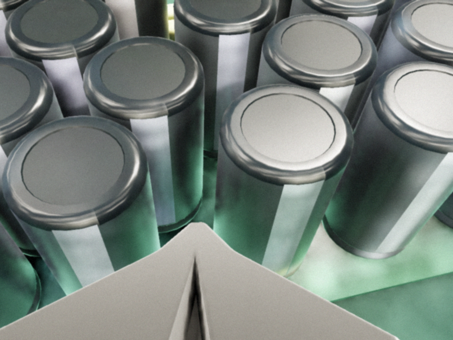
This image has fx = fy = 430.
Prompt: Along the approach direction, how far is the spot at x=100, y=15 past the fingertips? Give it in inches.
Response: 2.1

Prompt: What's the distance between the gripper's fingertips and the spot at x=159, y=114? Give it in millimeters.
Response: 37

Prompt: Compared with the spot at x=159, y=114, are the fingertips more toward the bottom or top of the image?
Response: bottom

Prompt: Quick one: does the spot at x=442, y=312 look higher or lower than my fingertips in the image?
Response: lower

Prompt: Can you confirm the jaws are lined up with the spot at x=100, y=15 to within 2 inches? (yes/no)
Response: no

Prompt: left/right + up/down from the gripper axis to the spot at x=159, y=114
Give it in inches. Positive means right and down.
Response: [-0.4, -1.2]

